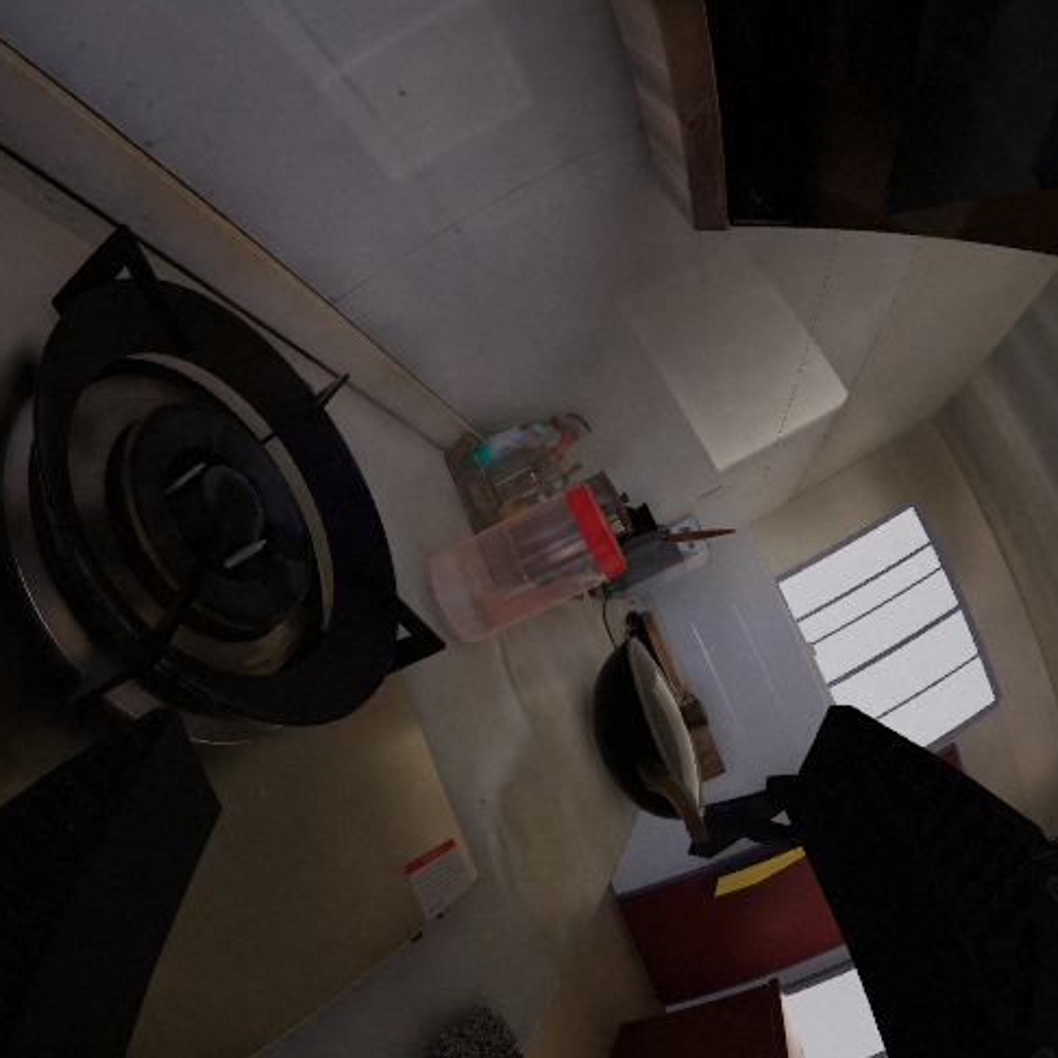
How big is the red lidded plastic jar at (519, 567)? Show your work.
Real size ≈ 15.6 cm
Opposite edges: (436, 609), (582, 536)
Size in the image = √((582 - 436)² + (609 - 536)²) = 163 px
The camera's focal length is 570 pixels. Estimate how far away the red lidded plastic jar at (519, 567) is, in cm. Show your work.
Depth = focal length × real size / size in the image = 570 × 15.6 / 163 = 54.6 cm
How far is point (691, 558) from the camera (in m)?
1.92
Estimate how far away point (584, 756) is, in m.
0.75
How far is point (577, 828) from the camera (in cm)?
58.8
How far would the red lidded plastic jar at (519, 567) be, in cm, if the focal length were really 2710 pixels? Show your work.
Depth = focal length × real size / size in the image = 2710 × 15.6 / 163 = 259.4 cm
